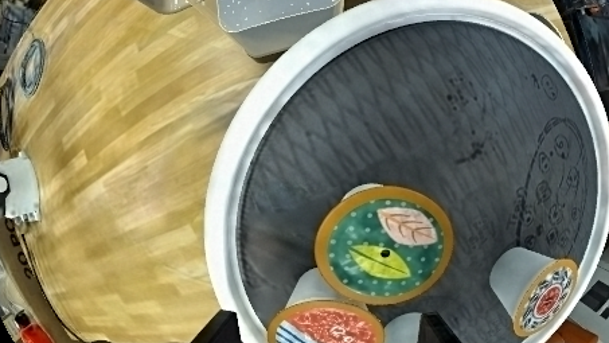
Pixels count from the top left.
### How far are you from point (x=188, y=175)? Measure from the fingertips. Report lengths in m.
Point (x=188, y=175) sits 0.307 meters from the gripper's fingertips.

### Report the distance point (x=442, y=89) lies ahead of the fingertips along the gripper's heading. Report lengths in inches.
Along the gripper's pointing direction, point (x=442, y=89) lies ahead of the fingertips by 0.9 inches.

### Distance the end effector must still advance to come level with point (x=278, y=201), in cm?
Counting only the direction the gripper points, point (x=278, y=201) is ahead of the jaw tips by 3.1 centimeters.

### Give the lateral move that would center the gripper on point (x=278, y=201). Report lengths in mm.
The horizontal offset in the image from the tool tip to point (x=278, y=201) is 26 millimeters to the left.

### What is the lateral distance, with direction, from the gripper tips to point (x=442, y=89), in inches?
Laterally, point (x=442, y=89) lies away from the gripper tips by 2.4 inches to the right.

